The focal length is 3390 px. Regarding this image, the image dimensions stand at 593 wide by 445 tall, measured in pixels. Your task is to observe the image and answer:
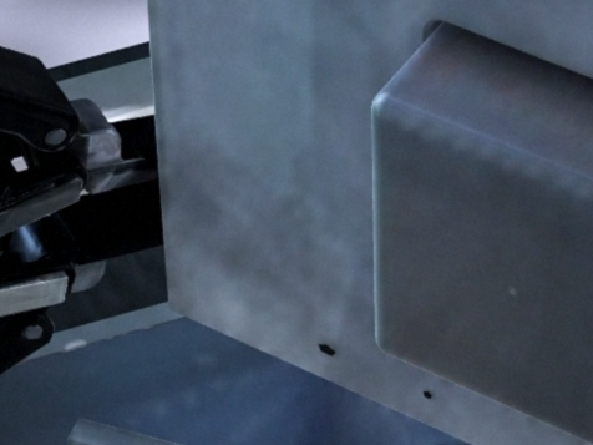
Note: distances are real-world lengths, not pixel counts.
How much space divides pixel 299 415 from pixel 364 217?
5.032 ft

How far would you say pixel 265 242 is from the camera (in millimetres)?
882

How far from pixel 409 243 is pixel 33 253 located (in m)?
0.18

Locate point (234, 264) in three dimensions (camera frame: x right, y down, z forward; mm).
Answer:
(-16, 11, 895)

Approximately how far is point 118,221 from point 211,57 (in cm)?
11.8

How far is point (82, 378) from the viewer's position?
7.908 ft

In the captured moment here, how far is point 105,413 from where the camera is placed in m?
2.38

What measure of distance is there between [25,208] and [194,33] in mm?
90

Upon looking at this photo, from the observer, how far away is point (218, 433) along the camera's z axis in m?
2.37

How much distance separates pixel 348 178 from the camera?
0.85 metres

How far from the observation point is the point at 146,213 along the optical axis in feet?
3.15

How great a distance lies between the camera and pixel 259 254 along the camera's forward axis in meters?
0.89

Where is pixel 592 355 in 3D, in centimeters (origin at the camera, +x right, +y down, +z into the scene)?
(6.9, 3.1, 78.7)

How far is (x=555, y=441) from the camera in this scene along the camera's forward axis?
0.86 metres

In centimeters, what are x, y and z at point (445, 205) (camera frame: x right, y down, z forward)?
(3.4, -0.4, 78.3)

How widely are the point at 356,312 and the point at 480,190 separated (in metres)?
0.11

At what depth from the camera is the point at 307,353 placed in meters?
0.90
